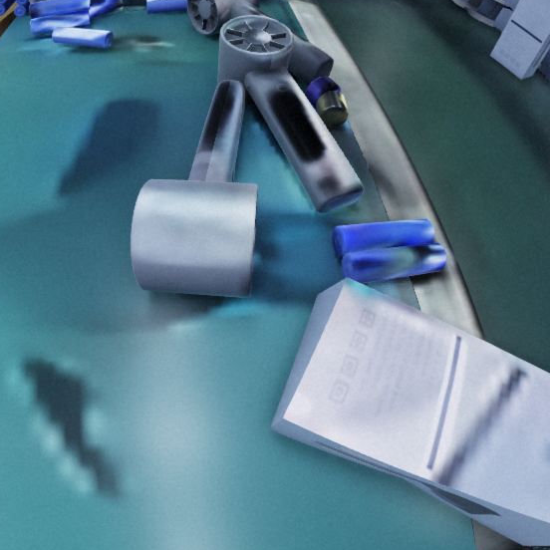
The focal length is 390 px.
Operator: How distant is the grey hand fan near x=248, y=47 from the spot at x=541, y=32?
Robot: Straight line: 46.2 cm.
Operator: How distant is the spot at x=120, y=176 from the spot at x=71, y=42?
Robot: Straight line: 20.7 cm.
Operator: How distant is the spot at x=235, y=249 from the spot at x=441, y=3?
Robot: Straight line: 74.7 cm.
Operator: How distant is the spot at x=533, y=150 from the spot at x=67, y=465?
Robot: Straight line: 49.3 cm.
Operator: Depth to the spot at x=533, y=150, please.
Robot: Close to 35.0 cm.
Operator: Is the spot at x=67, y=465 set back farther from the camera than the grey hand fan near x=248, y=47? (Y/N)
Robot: N
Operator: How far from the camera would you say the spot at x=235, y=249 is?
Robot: Estimated at 16.0 cm.
